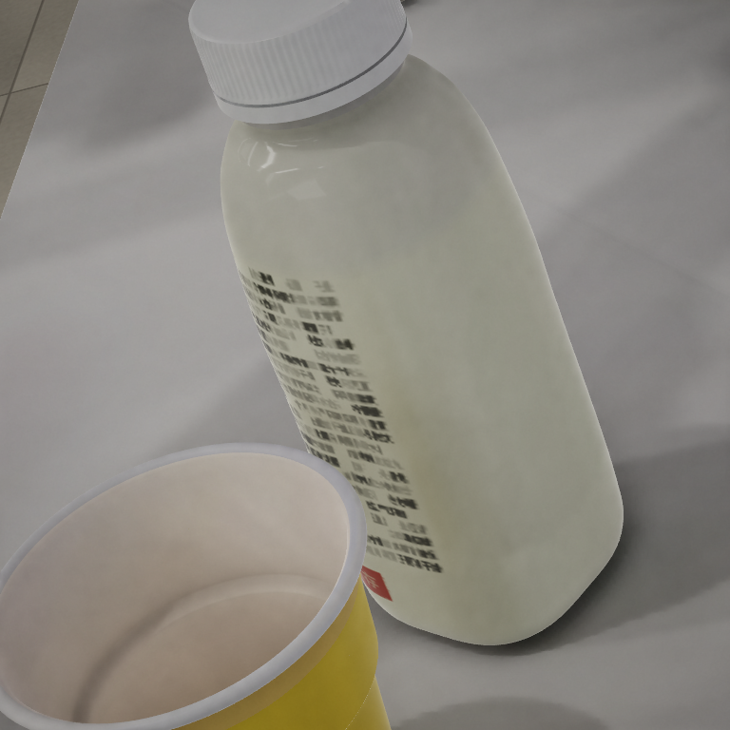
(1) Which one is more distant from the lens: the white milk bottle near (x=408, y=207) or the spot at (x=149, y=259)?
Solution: spot at (x=149, y=259)
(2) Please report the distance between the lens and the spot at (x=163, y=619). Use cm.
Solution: 49.2
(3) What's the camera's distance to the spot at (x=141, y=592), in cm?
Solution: 48.9
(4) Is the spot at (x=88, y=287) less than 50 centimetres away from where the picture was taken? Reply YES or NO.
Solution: NO
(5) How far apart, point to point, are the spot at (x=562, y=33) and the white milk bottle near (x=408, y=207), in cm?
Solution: 27.9
